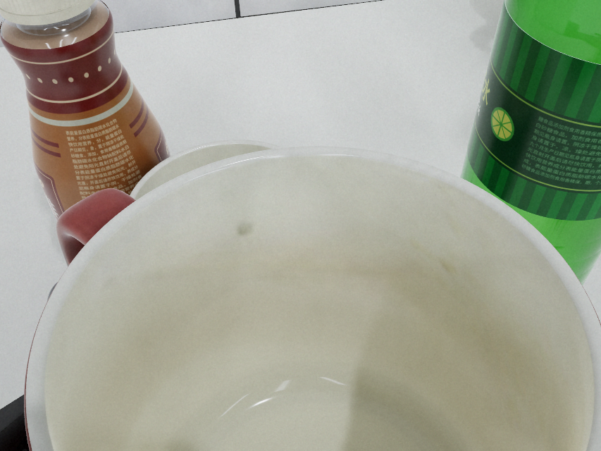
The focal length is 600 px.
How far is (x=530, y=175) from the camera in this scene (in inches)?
7.68

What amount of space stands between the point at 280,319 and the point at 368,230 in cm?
4.1

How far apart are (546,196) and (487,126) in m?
0.030

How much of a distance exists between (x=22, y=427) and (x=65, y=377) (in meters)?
0.014

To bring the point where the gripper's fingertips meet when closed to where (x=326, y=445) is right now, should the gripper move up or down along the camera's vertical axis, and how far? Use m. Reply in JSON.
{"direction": "down", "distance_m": 0.020}

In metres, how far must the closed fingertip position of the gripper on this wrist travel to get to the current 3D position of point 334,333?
0.041

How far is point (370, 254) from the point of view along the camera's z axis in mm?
133

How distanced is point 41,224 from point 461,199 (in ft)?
0.956

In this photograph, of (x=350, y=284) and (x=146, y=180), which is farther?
(x=146, y=180)

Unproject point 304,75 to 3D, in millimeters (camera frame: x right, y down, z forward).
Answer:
(3, -107, 428)

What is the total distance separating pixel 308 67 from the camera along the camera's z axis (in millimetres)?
435

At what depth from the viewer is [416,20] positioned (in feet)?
1.557

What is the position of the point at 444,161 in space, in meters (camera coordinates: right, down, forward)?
(0.088, -0.039, 0.367)

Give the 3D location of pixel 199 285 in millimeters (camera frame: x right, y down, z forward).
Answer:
(-22, 13, 131)

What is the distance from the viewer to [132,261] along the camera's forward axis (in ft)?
0.348

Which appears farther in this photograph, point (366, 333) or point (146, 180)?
point (146, 180)

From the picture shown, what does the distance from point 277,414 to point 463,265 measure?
7.5 centimetres

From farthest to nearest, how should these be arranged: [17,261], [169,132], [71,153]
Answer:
1. [169,132]
2. [17,261]
3. [71,153]

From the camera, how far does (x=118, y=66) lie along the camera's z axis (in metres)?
0.228

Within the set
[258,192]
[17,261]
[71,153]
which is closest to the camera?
[258,192]

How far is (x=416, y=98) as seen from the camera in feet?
1.341

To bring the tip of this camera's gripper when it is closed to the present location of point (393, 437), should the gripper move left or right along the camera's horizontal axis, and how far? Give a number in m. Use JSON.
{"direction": "right", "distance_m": 0.021}

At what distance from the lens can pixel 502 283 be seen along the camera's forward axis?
10.9cm

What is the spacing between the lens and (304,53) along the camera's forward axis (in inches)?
17.58

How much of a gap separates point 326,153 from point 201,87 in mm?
330

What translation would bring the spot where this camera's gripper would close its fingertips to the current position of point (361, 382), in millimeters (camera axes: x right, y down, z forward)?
(14, 5, 46)

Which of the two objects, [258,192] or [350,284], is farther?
[350,284]
